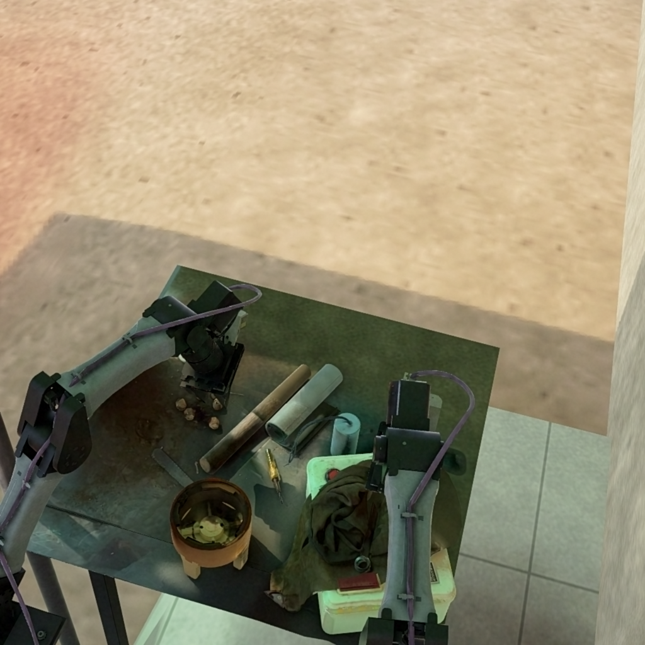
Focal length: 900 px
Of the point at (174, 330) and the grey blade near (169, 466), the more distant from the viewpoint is the grey blade near (169, 466).
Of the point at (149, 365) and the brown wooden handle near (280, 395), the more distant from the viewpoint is the brown wooden handle near (280, 395).
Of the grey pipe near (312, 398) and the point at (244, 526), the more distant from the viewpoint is the grey pipe near (312, 398).
